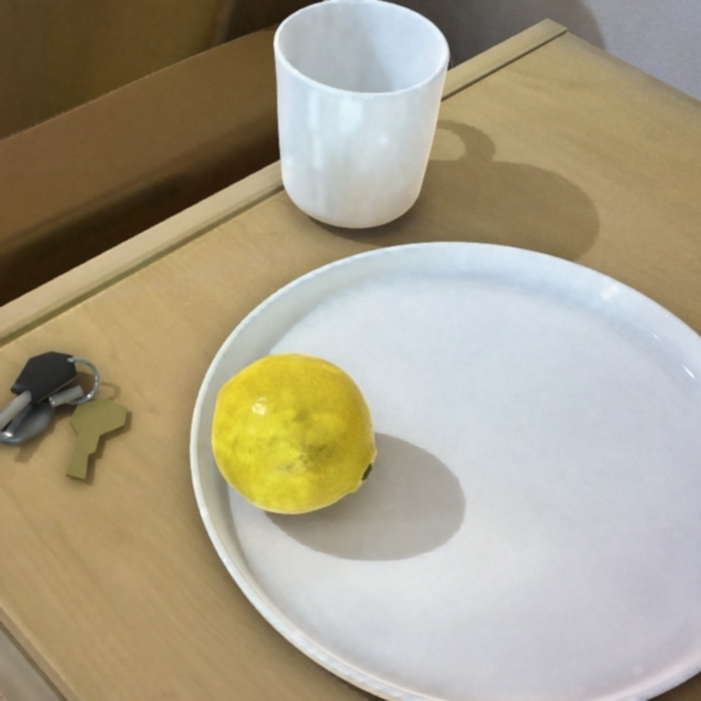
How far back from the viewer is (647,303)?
1.831ft

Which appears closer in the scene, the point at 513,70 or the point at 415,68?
the point at 415,68

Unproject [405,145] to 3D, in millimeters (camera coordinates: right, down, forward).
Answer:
(29, -107, 565)

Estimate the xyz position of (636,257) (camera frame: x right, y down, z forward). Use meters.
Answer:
(0.162, -0.052, 0.615)

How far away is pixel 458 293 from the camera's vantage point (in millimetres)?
575

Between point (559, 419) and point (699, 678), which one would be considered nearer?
point (699, 678)

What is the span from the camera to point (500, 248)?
22.82 inches

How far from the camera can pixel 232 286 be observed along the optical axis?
1.895 feet

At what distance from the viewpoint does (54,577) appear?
452mm

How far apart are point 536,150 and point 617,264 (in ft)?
0.357

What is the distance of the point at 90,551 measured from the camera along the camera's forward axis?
0.461 meters

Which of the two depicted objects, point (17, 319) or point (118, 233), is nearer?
point (17, 319)

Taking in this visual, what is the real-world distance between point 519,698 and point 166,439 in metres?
0.197

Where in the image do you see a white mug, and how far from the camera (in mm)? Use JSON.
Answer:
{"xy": [349, 49], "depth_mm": 610}

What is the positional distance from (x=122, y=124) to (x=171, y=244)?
18.3 centimetres

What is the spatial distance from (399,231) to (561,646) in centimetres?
26.6

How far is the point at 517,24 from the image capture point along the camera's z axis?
104.9cm

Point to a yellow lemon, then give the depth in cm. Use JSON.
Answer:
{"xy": [284, 413], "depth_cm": 43.1}

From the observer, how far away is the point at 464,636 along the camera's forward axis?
43.8cm
